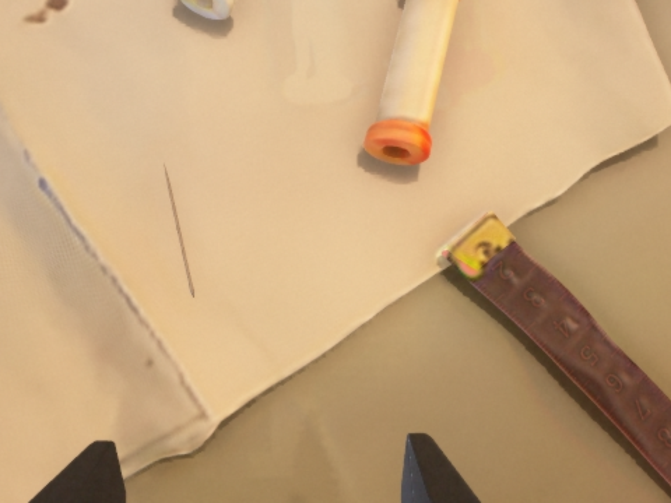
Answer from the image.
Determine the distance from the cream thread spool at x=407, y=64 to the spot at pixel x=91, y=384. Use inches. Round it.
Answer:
The distance is about 5 in.
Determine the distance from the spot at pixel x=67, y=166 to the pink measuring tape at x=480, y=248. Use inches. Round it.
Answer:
The distance is about 4 in.
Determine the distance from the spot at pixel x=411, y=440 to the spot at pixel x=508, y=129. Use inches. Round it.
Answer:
The distance is about 5 in.
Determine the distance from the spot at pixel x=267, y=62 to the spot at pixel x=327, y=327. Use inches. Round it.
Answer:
The distance is about 3 in.
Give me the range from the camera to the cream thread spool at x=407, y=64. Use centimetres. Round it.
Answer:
It's roughly 18 cm from the lens.
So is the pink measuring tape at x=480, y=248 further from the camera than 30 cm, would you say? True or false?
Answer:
false
